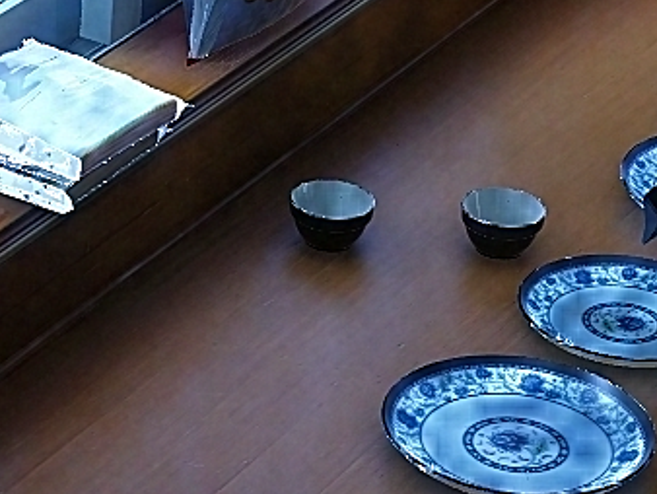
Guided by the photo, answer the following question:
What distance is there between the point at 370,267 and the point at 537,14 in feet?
1.575

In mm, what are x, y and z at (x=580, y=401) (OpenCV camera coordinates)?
(166, 102, 2441)

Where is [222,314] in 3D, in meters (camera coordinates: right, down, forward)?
(-0.073, 0.046, 2.526)

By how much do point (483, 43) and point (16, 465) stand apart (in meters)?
0.765

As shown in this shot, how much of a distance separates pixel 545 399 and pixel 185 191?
32.5 cm

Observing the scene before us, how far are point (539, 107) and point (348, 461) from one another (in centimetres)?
56.8

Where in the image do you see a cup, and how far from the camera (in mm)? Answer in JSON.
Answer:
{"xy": [514, 224], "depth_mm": 2656}

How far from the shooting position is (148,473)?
2.335 metres

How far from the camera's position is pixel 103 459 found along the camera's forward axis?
2.345m

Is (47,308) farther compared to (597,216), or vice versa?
(597,216)

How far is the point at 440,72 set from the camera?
2899 millimetres

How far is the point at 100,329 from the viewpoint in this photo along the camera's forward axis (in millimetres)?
2493

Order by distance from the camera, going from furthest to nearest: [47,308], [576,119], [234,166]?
[576,119] → [234,166] → [47,308]

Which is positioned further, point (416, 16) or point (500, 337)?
point (416, 16)

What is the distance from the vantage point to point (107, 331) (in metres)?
2.491

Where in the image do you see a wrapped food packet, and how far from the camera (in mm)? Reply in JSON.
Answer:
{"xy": [57, 94], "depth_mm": 2492}

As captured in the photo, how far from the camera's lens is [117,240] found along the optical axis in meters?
2.532

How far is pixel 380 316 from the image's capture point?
254.2 centimetres

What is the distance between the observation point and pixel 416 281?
8.502 feet
